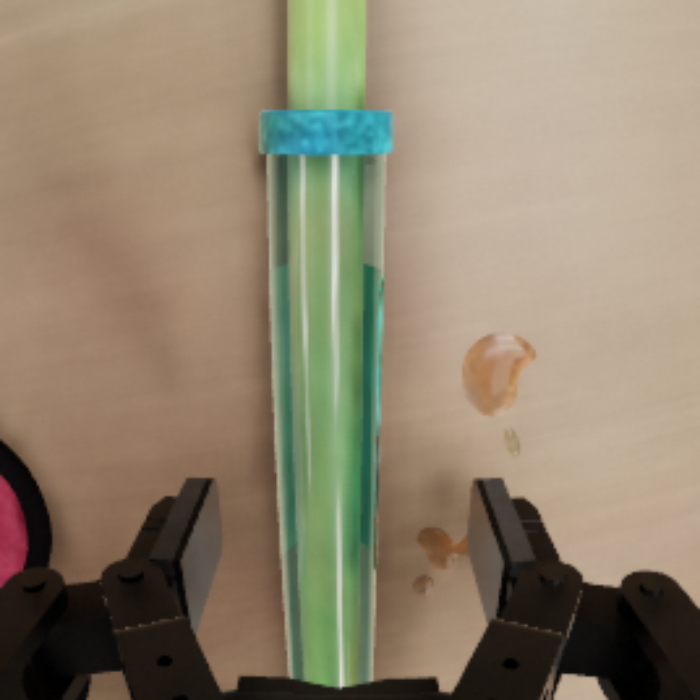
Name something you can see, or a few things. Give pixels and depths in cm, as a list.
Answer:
- brown stain [497, 364]: 18.5 cm

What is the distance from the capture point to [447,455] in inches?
7.69

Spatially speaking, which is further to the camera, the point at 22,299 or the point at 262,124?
the point at 22,299

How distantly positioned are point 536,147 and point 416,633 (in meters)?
0.16

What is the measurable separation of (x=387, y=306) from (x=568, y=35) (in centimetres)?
8.6

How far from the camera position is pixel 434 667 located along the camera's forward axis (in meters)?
0.23

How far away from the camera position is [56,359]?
18.4 centimetres

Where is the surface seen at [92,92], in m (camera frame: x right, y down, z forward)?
(-0.067, -0.066, 0.159)

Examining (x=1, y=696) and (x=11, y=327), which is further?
(x=11, y=327)

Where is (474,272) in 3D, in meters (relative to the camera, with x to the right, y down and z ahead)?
(0.033, -0.020, 0.177)

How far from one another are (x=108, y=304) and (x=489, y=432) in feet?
0.37

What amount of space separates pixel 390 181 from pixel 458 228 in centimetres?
2.1

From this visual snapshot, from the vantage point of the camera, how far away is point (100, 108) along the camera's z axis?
0.528ft

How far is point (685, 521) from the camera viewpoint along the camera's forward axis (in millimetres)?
206

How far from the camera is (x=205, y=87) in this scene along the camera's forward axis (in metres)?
0.16

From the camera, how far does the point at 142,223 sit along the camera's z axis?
17.1 centimetres

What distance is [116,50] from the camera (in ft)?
0.51
